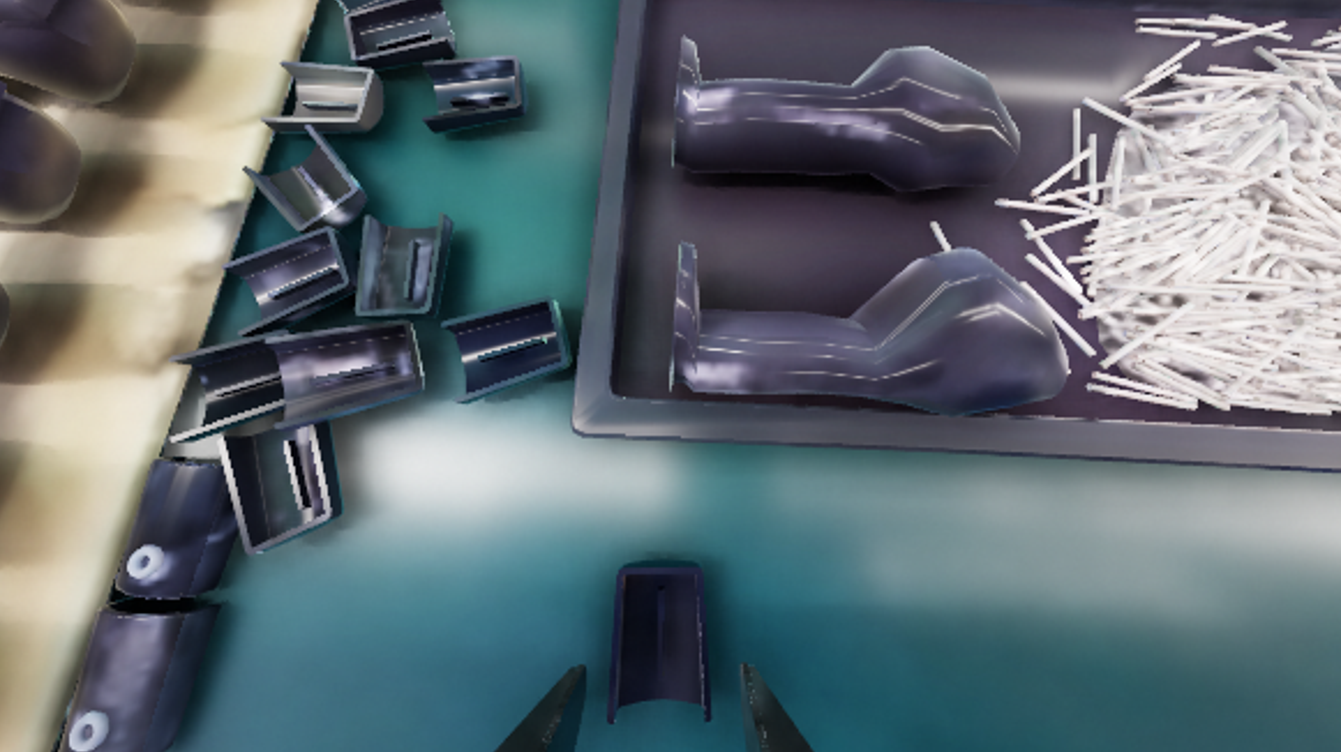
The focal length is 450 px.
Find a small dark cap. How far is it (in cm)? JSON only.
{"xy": [647, 656], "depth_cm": 9.9}
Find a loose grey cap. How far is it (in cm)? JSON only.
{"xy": [351, 88], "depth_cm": 13.7}
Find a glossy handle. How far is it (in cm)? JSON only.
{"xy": [38, 17], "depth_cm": 10.1}
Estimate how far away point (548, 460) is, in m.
0.112
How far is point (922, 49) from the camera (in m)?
0.114
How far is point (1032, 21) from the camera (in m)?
0.148
